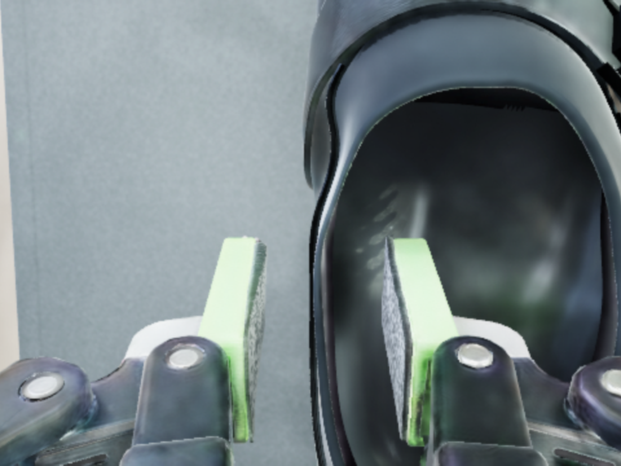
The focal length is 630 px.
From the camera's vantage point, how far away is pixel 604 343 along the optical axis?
154mm

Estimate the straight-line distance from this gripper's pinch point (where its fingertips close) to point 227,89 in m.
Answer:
0.100

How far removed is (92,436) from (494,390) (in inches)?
2.15

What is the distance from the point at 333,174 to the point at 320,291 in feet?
0.079

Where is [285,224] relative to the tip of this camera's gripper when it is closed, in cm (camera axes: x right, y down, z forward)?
(-1.2, -1.3, 7.8)

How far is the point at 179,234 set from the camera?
8.68 inches

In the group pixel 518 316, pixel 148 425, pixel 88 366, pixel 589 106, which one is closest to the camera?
pixel 148 425

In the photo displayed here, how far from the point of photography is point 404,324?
102 millimetres

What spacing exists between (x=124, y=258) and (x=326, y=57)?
0.129 metres

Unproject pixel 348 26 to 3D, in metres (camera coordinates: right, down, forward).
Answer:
(0.007, -0.040, 0.121)

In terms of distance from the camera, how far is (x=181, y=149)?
21.7cm

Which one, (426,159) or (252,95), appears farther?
(252,95)

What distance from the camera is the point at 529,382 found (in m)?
0.093

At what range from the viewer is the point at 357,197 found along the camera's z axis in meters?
0.163

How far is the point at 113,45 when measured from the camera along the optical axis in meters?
0.216

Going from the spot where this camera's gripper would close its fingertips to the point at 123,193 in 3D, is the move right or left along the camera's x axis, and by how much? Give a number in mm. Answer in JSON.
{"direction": "left", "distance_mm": 69}

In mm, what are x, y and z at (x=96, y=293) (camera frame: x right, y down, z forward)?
(-78, 22, 227)

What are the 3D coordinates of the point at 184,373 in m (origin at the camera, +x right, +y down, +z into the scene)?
(-0.018, 0.020, 0.088)

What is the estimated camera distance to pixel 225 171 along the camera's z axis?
215 mm

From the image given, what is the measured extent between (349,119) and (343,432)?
0.101 metres

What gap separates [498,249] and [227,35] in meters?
0.113

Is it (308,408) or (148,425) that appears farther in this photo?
(308,408)

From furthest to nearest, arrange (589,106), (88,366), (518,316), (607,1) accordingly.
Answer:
(88,366)
(518,316)
(607,1)
(589,106)

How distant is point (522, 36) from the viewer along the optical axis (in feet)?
0.347

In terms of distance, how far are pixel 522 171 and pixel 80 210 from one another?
5.90 inches

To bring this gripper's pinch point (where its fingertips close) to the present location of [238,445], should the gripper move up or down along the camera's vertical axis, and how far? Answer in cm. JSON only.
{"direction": "down", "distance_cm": 6.7}

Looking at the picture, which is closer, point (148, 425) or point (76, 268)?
point (148, 425)
